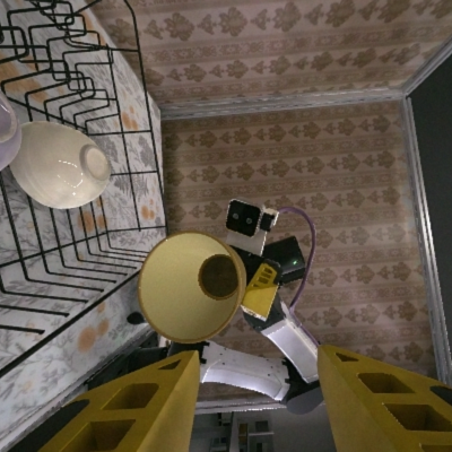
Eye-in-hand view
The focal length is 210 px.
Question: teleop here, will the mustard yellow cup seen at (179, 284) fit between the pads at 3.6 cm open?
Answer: No.

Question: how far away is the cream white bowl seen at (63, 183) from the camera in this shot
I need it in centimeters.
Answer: Roughly 26.0 cm.

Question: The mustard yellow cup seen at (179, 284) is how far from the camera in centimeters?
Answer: Roughly 19.0 cm.

